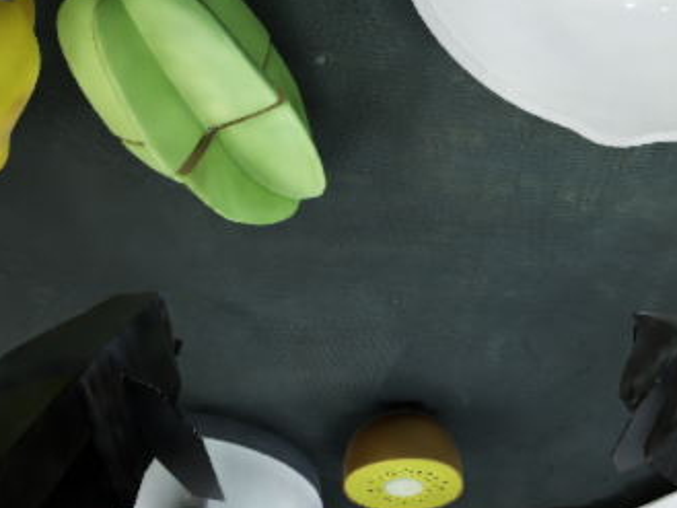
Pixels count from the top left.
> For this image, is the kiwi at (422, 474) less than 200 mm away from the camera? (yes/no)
no
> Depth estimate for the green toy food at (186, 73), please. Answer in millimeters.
179 mm
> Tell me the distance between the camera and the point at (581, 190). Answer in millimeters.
241 mm
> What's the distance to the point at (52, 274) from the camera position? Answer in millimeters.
278 mm
